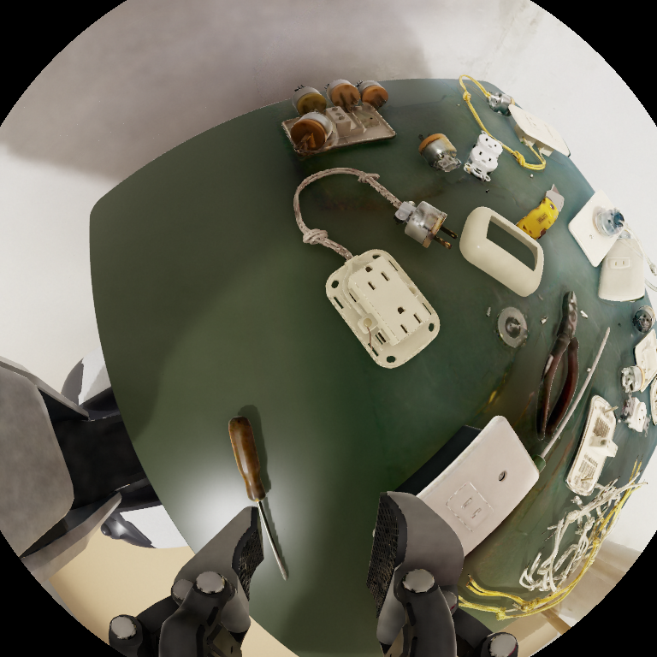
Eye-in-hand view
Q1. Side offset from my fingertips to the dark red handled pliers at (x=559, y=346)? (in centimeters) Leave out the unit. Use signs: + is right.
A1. 23

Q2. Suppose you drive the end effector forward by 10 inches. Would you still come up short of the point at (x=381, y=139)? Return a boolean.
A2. false

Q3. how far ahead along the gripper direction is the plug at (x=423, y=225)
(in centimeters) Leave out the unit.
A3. 11

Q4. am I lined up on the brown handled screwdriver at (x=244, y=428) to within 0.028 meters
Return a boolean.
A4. false

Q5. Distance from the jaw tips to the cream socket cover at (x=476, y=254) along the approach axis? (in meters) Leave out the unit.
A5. 0.12

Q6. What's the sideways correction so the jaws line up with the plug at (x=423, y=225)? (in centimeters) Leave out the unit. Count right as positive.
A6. 8

